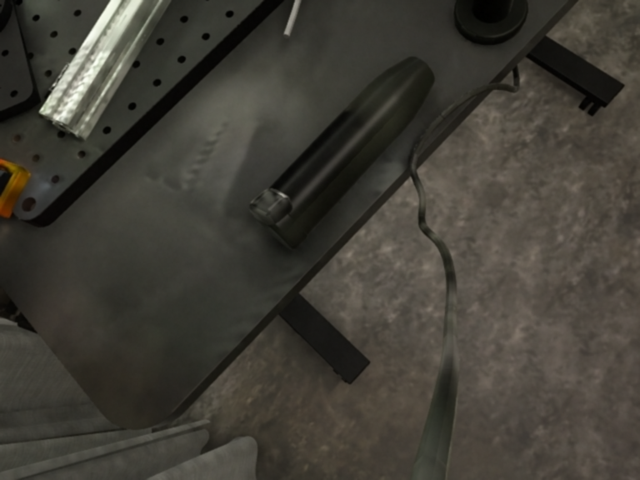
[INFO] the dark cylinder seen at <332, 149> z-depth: 32.3 cm.
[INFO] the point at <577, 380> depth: 118.2 cm.
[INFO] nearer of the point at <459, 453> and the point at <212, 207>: The point at <212, 207>.
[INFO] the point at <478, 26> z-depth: 36.8 cm.
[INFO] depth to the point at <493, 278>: 127.8 cm.
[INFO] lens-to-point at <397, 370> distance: 124.2 cm.
